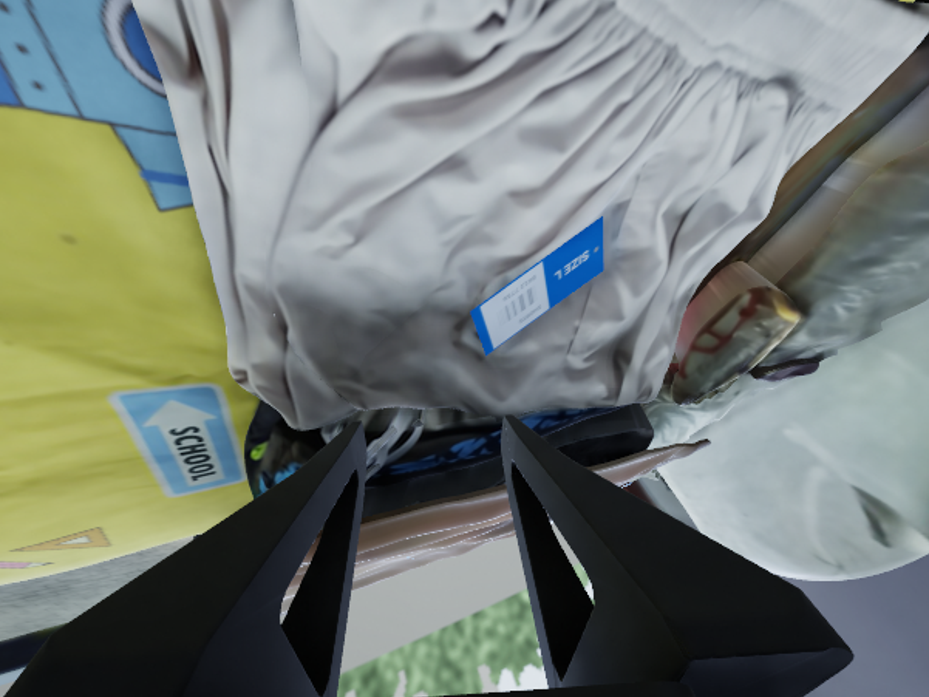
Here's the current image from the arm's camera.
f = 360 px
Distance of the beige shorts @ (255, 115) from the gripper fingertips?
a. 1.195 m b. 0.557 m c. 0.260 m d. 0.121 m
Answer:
d.
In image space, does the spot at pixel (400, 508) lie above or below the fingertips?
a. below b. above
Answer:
a.
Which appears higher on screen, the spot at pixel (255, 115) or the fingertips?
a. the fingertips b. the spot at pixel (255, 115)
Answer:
b.
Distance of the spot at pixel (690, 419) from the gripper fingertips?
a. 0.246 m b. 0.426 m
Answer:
b.
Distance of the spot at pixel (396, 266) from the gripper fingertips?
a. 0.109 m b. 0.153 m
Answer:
a.
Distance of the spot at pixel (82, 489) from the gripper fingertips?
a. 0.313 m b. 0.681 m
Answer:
a.
